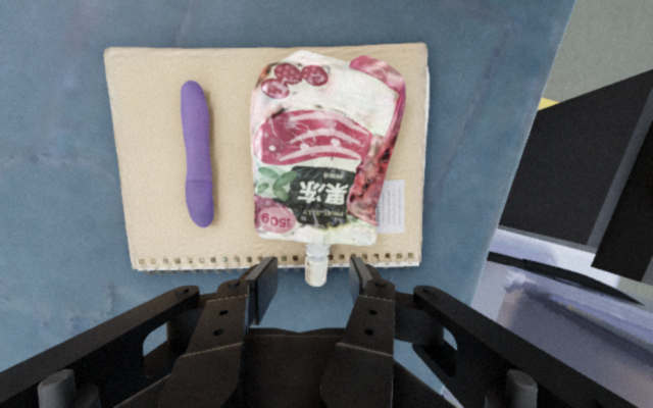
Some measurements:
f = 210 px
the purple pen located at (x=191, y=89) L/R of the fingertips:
left
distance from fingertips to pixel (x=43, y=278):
233 millimetres
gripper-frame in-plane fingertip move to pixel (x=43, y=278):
227 millimetres left / 22 millimetres down
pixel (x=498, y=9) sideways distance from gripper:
132 millimetres right
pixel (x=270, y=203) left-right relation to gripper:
left
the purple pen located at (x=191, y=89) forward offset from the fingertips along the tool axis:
7 millimetres
